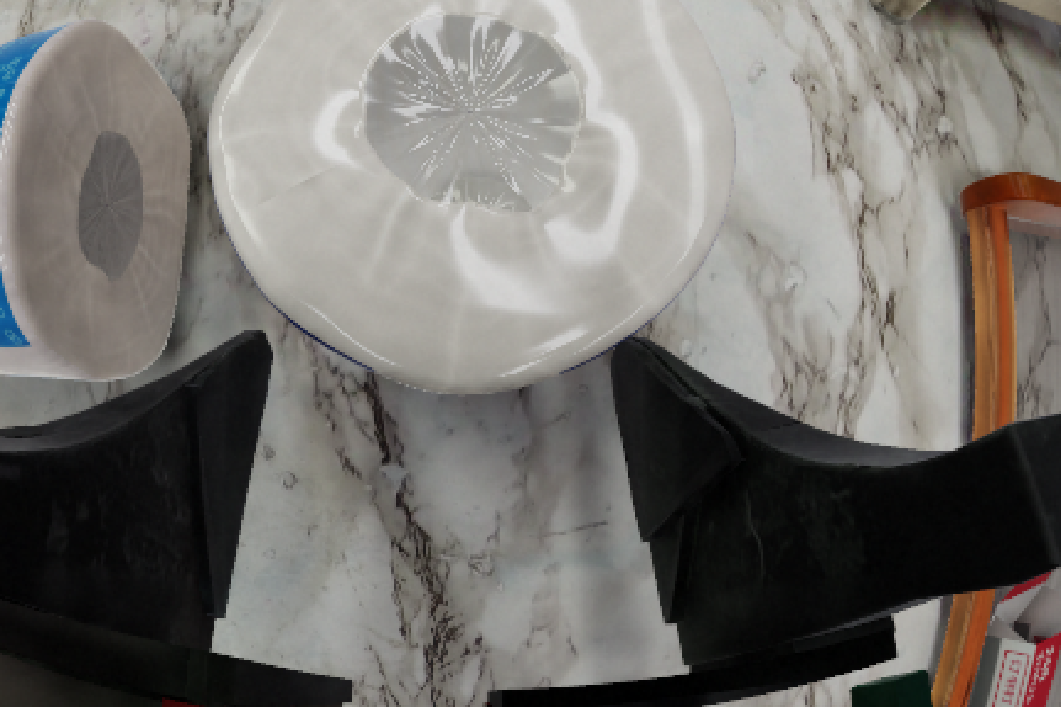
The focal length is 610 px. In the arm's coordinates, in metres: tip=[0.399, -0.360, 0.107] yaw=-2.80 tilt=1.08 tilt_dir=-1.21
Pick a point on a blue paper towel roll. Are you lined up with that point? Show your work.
Blue paper towel roll: pixel (52, 205)
Spot straight below the gripper: (454, 347)
Error right in the image ≈ -0.102 m
Error up in the image ≈ 0.028 m
Image right, in the arm's axes = (cos(yaw), sin(yaw)) = (cos(-2.80), sin(-2.80)) = (-0.942, -0.335)
Image up, in the arm's axes = (-sin(yaw), cos(yaw)) = (0.335, -0.942)
Move = error right × image right + error up × image up = -0.102 × (-0.942, -0.335) + 0.028 × (0.335, -0.942) = (0.105, 0.008) m
Target = tip + move = (0.399, -0.360) + (0.105, 0.008) = (0.504, -0.352) m
Distance to move = √(0.105² + 0.008²) = 0.105 m
Lined up (within 0.02 m)? 0.105 ≥ 0.02, so no
